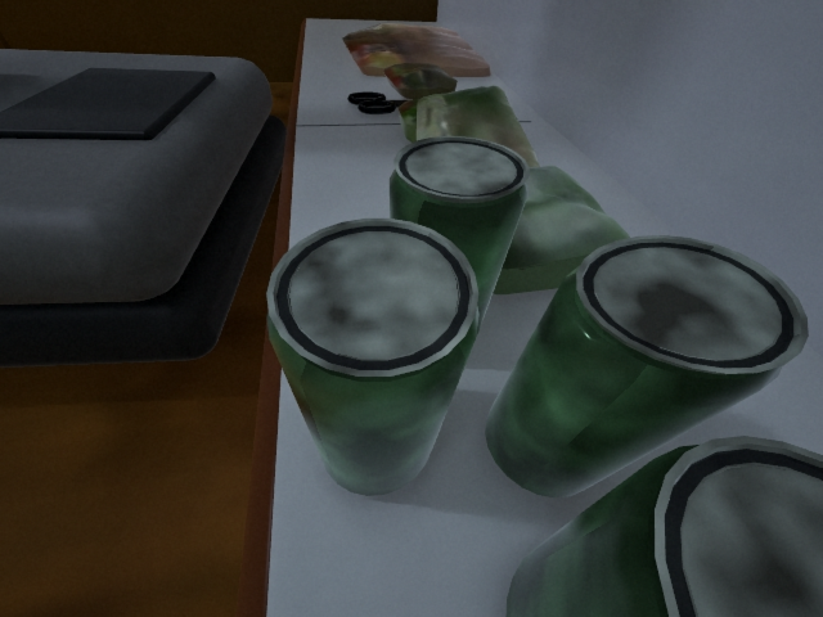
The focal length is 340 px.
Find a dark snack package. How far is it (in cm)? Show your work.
Location: (439, 82)
Edges: (388, 81), (457, 81)
Apparent span = 457 − 388 = 69 px
Actual span ≈ 9.4 cm
Distance = focal length × actual span / apparent span = 340 × 9.4 / 69 = 46.3 cm
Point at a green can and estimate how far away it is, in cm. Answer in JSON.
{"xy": [349, 300], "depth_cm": 9.4}
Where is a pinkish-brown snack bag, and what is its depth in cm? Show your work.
Location: (400, 43)
Edges: (347, 50), (472, 50)
Apparent span = 472 − 347 = 125 px
Actual span ≈ 25.8 cm
Distance = focal length × actual span / apparent span = 340 × 25.8 / 125 = 70.2 cm
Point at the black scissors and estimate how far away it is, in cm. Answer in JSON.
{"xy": [369, 107], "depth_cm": 47.2}
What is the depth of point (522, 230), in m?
0.245
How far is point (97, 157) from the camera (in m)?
0.284
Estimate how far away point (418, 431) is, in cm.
10.8
